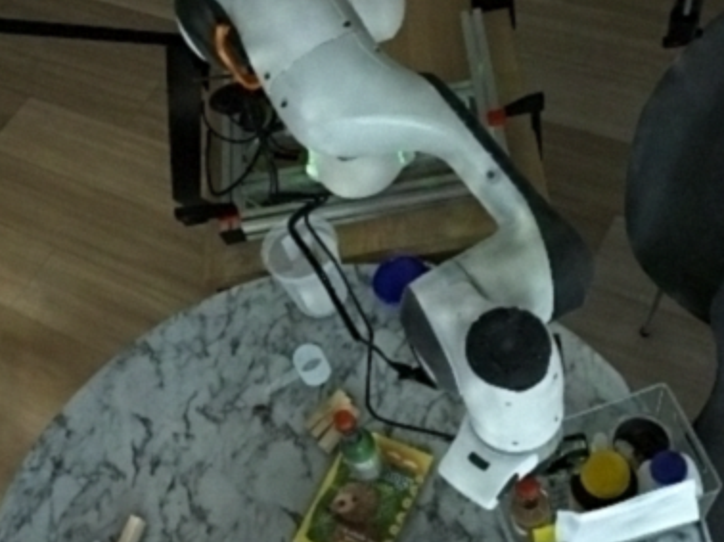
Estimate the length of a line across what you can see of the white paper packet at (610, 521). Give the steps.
Actual size ≈ 16.7 cm
Edge pixels: (555, 535), (696, 500)
Size in pixels = √((696 − 555)² + (535 − 500)²) = 145 px
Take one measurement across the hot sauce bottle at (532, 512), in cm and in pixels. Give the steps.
Actual size ≈ 4.9 cm
Edge pixels: (511, 512), (551, 512)
Size in pixels = 551 − 511 = 40 px
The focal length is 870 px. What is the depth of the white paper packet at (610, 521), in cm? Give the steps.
Depth = focal length × actual size / size in pixels = 870 × 16.7 / 145 = 100.2 cm
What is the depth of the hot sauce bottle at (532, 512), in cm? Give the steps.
Depth = focal length × actual size / size in pixels = 870 × 4.9 / 40 = 106.6 cm
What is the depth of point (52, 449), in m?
1.35
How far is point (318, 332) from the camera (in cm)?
136.0
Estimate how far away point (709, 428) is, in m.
1.47
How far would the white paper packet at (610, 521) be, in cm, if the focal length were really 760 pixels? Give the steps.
Depth = focal length × actual size / size in pixels = 760 × 16.7 / 145 = 87.5 cm
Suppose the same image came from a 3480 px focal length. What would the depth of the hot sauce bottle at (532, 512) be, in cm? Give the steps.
Depth = focal length × actual size / size in pixels = 3480 × 4.9 / 40 = 426.3 cm
